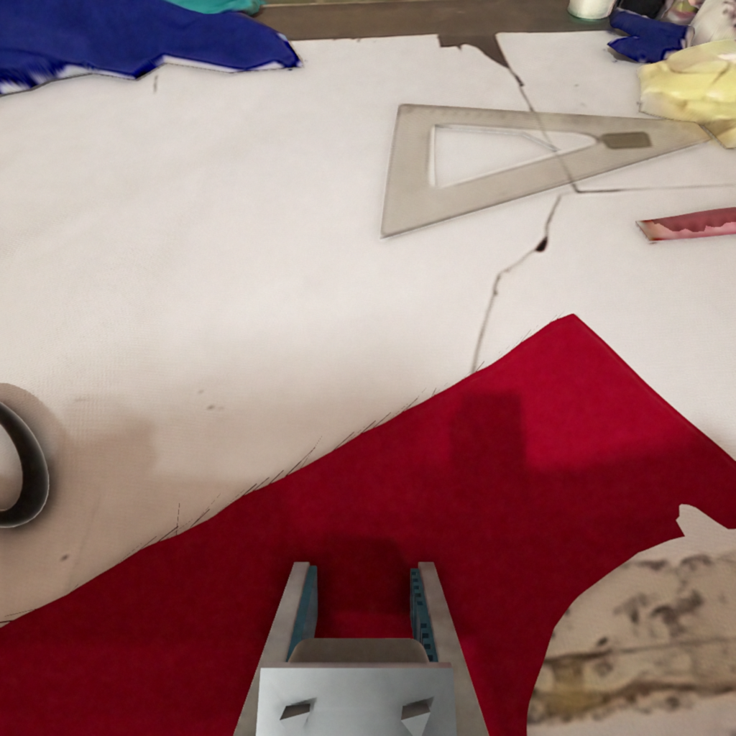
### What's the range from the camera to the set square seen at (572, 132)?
32.7 cm

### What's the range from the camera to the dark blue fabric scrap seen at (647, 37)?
39.1 cm

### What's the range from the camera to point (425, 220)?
27.2 cm

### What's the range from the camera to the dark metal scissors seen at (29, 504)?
16.8 cm

